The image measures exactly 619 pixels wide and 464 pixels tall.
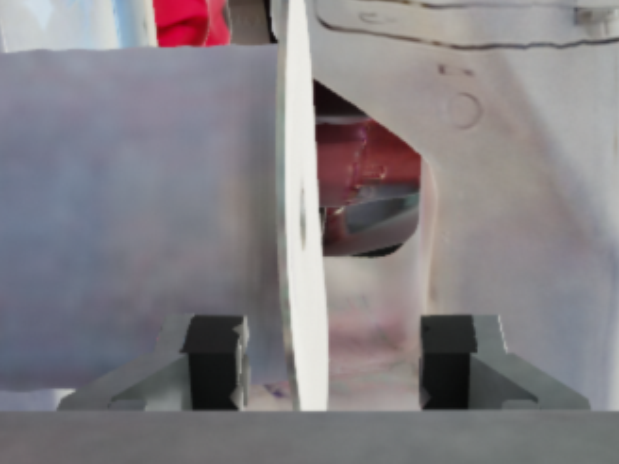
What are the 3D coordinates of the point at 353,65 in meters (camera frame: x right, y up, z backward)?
(0.016, 0.059, -0.402)

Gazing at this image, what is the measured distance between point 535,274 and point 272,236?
216mm

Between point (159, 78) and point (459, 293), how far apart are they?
22.7cm

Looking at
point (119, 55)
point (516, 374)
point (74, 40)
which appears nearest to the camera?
point (516, 374)

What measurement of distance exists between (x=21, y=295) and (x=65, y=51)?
0.062 metres

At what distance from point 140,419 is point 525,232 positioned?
0.287 meters

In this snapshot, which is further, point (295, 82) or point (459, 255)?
point (459, 255)

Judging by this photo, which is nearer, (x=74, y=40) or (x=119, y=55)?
(x=119, y=55)

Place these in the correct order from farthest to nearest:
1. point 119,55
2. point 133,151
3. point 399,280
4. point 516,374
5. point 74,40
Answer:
point 399,280 > point 74,40 > point 119,55 > point 133,151 > point 516,374

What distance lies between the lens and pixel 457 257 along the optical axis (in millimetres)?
449

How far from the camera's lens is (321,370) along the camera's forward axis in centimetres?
31.0

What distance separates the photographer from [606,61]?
0.379 meters

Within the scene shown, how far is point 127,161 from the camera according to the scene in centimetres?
24.6

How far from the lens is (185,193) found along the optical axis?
245 millimetres

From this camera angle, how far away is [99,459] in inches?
6.00

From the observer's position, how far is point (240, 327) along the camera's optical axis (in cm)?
20.6

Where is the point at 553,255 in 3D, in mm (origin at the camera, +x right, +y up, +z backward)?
(93, -9, -428)

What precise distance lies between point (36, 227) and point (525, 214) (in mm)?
222

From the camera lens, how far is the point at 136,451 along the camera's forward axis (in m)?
0.154

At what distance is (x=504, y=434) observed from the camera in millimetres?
154

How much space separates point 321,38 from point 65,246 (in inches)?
7.09

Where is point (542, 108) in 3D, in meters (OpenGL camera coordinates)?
(0.079, 0.042, -0.382)

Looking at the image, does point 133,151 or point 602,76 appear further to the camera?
point 602,76
